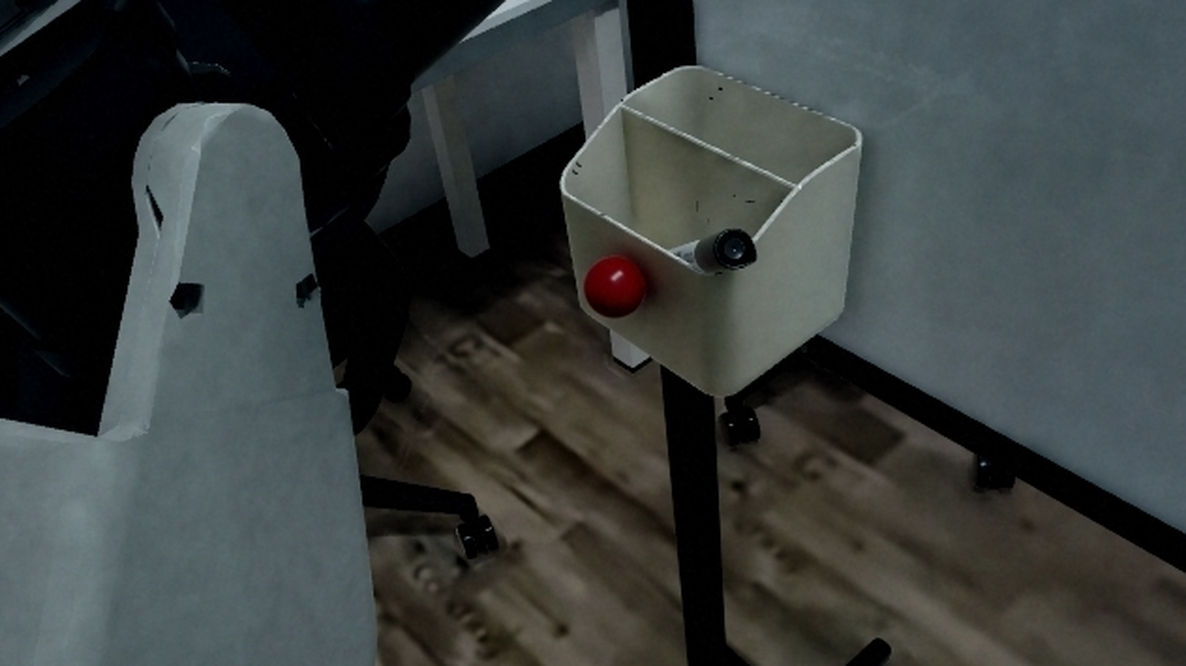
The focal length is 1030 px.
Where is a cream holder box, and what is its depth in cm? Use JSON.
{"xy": [625, 196], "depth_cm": 56.4}
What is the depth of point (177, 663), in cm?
18.0
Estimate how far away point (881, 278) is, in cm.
52.1
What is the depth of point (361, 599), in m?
0.225
